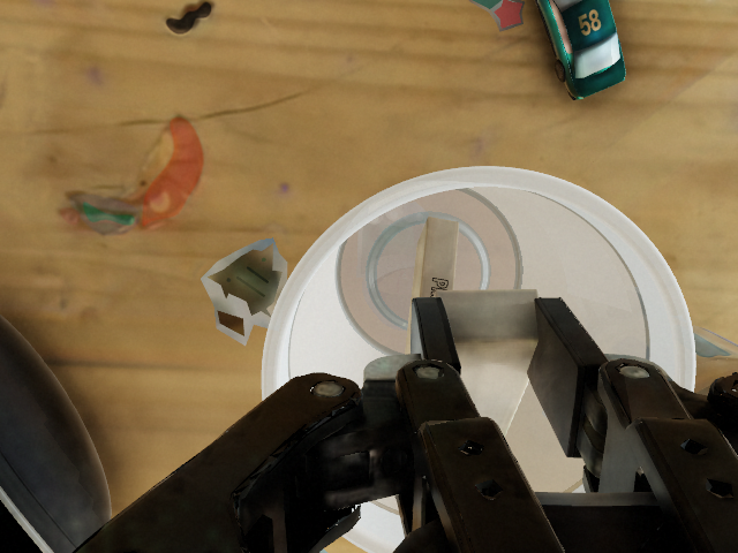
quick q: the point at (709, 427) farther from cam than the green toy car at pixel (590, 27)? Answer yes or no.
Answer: no
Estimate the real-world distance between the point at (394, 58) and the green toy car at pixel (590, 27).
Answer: 8.1 centimeters
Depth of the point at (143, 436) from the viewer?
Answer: 33.4 centimeters
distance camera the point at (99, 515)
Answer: 29.7 centimeters
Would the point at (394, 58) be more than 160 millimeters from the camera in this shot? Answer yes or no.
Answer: yes
